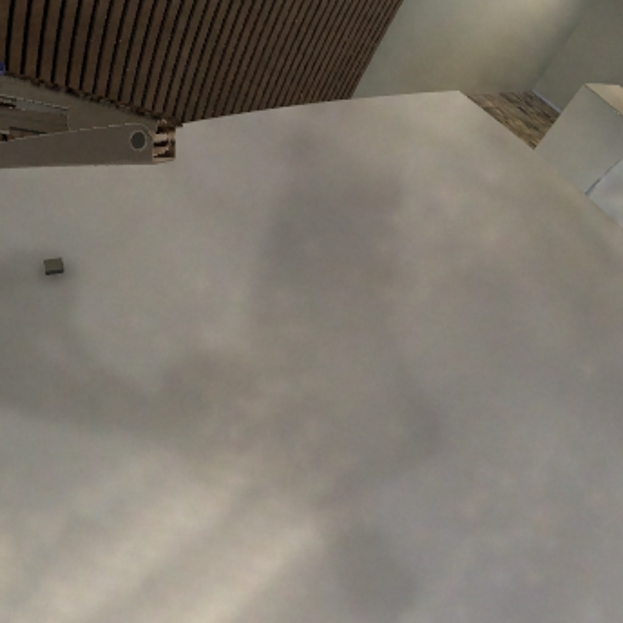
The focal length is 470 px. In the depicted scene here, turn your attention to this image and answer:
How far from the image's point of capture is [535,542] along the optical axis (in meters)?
0.27

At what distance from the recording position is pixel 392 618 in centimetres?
21.5

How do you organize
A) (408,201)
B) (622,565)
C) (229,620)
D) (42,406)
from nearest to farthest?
(229,620), (42,406), (622,565), (408,201)

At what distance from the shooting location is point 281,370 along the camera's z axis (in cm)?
29.4

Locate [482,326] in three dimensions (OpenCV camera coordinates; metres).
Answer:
(0.147, 0.015, 0.390)

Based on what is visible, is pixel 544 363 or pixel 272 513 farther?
pixel 544 363

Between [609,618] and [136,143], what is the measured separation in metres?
0.38

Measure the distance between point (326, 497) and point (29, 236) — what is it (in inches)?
9.66

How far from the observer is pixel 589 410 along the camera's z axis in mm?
371

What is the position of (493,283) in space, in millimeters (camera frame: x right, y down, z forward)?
(177, -26, 438)

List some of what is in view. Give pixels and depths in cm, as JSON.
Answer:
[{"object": "stapler", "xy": [84, 131], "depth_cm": 10.5}]

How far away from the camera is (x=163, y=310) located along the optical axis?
28.8 centimetres

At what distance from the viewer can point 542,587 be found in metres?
0.25

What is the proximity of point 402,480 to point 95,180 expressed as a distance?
0.30 metres

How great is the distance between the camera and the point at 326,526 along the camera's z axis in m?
0.24

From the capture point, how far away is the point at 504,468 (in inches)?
11.89

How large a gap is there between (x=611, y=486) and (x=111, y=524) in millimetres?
362

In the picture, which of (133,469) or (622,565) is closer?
(133,469)
